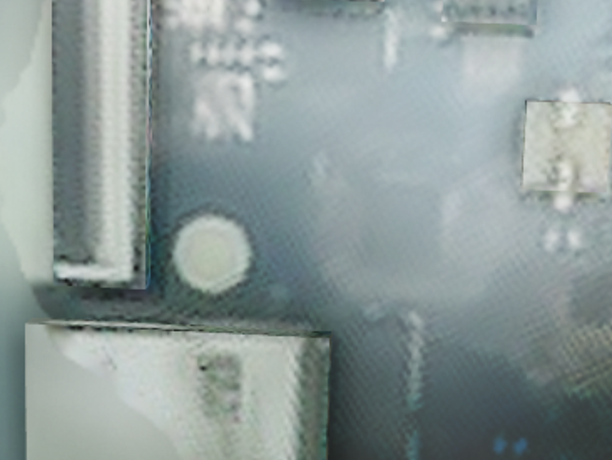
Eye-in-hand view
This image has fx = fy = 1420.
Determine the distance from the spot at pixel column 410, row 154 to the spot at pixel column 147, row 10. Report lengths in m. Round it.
0.02

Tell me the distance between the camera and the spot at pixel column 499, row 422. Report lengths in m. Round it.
0.11

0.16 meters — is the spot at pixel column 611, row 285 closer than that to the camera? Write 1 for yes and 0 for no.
1

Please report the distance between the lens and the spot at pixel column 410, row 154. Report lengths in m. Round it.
0.11

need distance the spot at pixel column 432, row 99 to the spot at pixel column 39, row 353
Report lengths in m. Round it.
0.04

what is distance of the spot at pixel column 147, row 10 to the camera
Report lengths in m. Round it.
0.11

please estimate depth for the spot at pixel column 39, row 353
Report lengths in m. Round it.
0.11

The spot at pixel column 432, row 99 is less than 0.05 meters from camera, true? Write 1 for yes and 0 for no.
0

